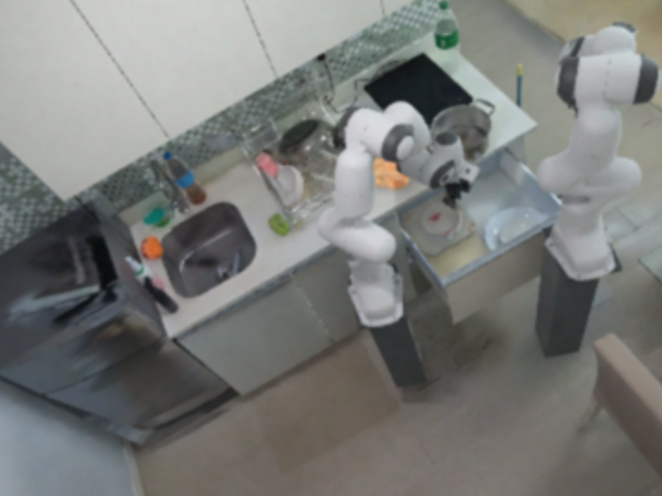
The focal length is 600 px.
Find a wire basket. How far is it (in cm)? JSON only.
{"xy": [263, 124], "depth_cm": 221.5}
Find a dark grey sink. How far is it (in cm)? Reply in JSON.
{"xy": [199, 237], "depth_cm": 257.6}
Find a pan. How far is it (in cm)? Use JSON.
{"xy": [302, 140], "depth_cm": 224.9}
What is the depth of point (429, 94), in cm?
237.6
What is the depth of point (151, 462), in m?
2.912
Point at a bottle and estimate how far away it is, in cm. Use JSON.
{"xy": [175, 169], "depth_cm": 229.9}
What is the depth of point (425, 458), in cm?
254.7
